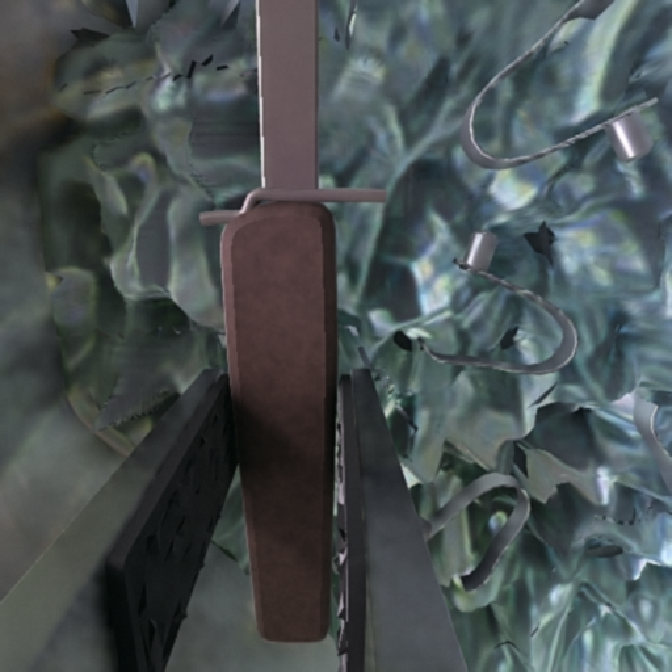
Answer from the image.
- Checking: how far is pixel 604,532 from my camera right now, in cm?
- 13 cm.
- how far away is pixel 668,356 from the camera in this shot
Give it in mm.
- 105 mm.
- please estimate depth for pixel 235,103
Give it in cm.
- 10 cm.
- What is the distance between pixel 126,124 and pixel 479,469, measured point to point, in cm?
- 13 cm.
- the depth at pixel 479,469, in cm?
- 13 cm.
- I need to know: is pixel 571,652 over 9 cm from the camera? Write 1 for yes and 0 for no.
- 1
